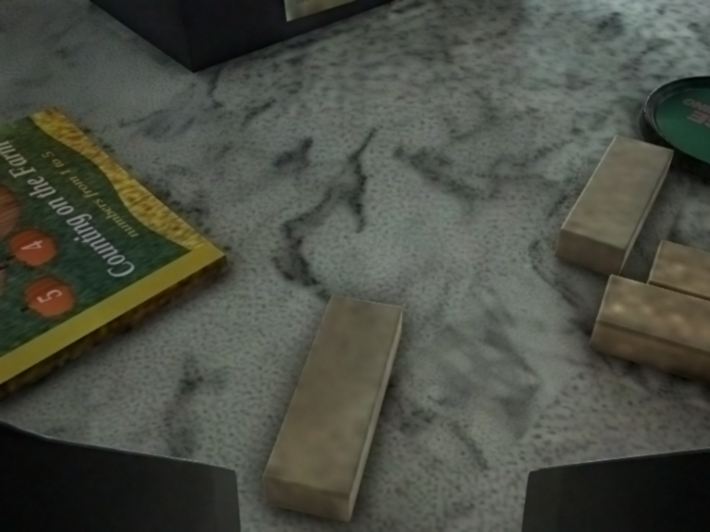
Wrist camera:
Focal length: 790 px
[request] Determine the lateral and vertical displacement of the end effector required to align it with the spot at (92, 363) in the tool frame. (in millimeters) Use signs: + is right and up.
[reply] [-94, -73]
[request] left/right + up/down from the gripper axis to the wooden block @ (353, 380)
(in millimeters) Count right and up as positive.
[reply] [-4, -64]
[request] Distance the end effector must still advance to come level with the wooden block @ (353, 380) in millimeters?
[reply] 122
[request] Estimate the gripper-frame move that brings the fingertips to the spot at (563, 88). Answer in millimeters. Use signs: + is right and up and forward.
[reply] [104, -20, 322]
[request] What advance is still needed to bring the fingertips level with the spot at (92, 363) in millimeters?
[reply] 146
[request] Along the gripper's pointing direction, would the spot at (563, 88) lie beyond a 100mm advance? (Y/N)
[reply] Y
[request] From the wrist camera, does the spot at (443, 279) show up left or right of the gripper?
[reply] right
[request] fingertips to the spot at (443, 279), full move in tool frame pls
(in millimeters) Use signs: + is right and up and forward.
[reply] [30, -61, 185]
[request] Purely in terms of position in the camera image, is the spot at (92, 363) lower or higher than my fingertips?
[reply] higher
